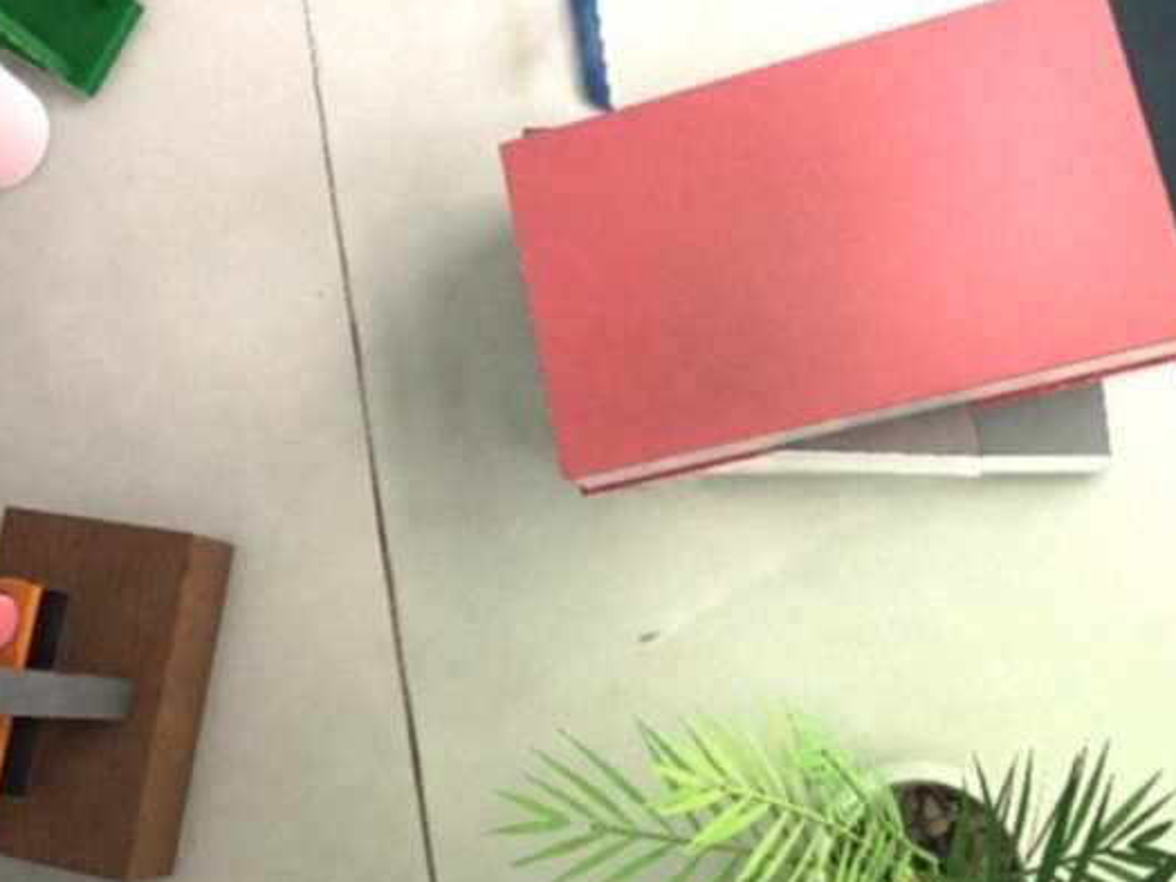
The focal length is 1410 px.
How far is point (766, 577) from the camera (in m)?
0.695
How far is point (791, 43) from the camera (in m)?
0.732
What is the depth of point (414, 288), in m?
0.768
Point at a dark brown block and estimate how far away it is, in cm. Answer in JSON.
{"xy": [86, 593], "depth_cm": 74.1}
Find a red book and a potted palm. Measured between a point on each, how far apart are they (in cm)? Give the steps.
Red book: pixel (1069, 265), depth ~ 57.8 cm
Potted palm: pixel (939, 835), depth ~ 58.6 cm
Offset in the image plane ~ 24.0 cm
Depth offset = 58.6 - 57.8 = 0.8 cm
Straight-line distance = sqrt(offset in the image plane**2 + depth offset**2) = sqrt(24.0**2 + 0.8**2) = 24.0 cm
